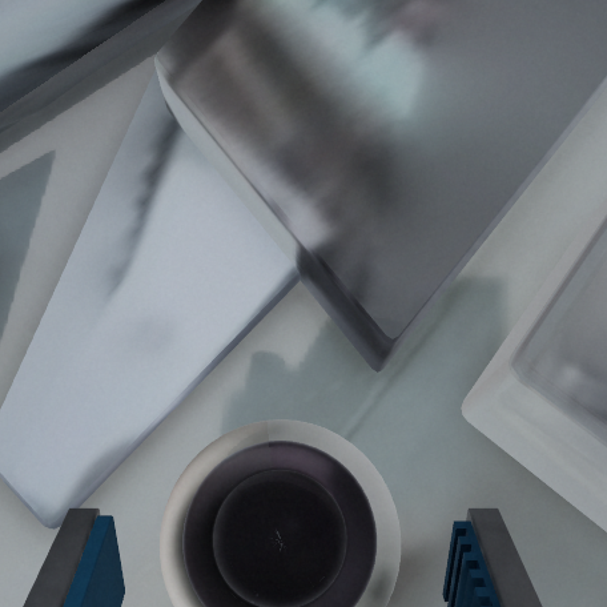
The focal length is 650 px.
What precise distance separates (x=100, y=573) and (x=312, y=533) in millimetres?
47

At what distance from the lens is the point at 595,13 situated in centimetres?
25.3

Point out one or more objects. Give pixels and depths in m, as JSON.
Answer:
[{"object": "pale angular block", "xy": [103, 338], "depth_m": 0.229}]

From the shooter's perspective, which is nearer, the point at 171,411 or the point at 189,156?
the point at 171,411

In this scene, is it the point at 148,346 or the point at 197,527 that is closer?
the point at 197,527

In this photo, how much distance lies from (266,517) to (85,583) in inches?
1.77

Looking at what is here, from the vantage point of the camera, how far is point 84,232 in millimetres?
244

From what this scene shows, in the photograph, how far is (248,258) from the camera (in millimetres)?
242

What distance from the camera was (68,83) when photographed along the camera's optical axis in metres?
0.268

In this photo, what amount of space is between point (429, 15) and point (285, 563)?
0.206 m

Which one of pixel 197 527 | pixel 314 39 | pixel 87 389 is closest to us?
pixel 197 527

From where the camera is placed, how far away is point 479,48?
24.6 cm

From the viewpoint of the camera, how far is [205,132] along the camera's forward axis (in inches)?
9.35

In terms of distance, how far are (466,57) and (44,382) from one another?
191 mm

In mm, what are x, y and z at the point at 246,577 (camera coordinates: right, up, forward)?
(-12, -59, 137)

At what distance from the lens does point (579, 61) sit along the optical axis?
245 mm

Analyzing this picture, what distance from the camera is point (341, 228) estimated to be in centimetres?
21.7

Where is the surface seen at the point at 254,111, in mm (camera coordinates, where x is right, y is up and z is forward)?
(-17, 68, 234)
